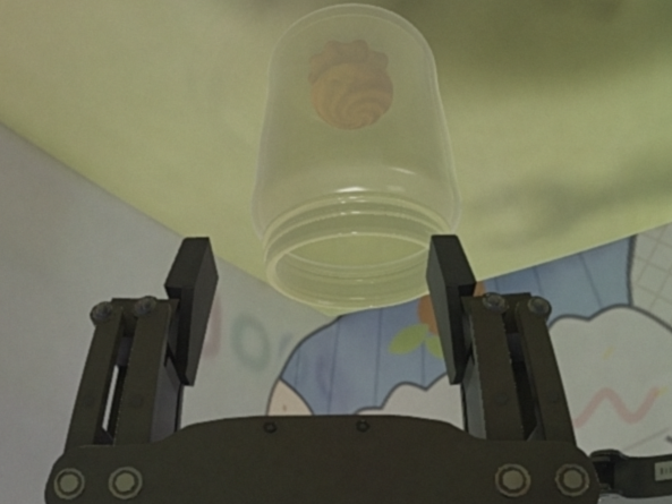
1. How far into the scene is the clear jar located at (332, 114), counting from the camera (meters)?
0.158 meters
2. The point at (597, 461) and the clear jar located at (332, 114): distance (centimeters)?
21.3 centimeters
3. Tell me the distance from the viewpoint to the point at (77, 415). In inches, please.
2.9 inches
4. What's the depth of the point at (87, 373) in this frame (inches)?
3.2 inches
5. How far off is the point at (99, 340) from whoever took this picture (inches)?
3.4 inches
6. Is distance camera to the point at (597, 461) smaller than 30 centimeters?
yes
